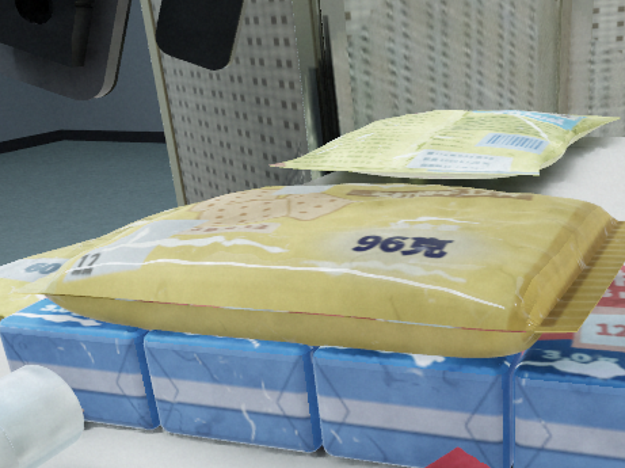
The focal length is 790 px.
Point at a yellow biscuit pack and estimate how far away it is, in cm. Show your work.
Location: (541, 243)
Edges: (105, 242), (609, 284)
Size in pixels = √((609 − 105)² + (284 − 242)²) = 506 px
Actual size ≈ 13.5 cm
Distance = focal length × actual size ÷ size in pixels = 790 × 13.5 ÷ 506 = 21.1 cm
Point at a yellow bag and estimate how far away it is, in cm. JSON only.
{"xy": [427, 148], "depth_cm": 47.9}
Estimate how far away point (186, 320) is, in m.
0.201
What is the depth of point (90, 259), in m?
0.211
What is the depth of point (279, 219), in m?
0.217
